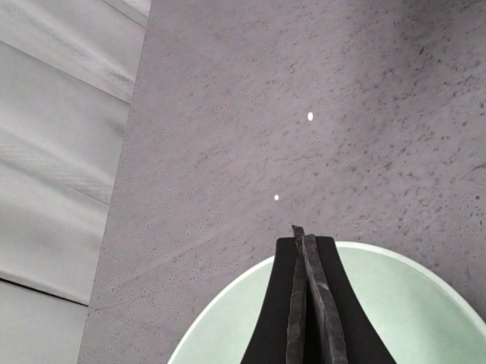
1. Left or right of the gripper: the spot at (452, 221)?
right
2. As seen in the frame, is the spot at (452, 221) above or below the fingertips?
above
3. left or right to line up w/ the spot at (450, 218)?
right
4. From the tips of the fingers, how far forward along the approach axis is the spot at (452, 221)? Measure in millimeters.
about 145 mm
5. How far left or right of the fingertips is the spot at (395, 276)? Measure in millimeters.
42 mm to the right
